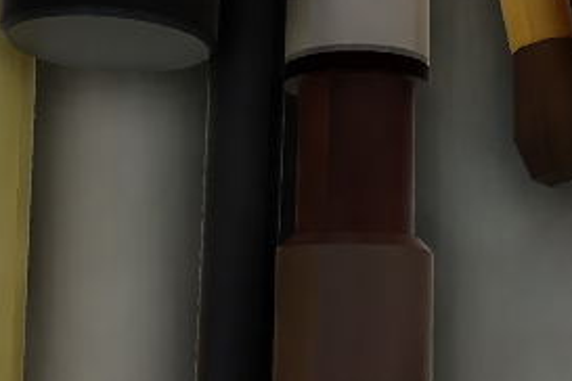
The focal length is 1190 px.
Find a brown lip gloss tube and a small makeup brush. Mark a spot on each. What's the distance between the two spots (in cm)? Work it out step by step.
Brown lip gloss tube: pixel (327, 342), depth ≈ 10.2 cm
Small makeup brush: pixel (545, 137), depth ≈ 10.8 cm
Gap in the image plane ≈ 2.7 cm
Depth gap = 10.8 - 10.2 = 0.6 cm
Straight-line distance = sqrt(gap in the image plane^2 + depth gap^2) = sqrt(2.7^2 + 0.6^2) = 2.8 cm
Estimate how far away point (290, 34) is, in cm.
10.8
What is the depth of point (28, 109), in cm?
11.4
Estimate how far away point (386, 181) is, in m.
0.105
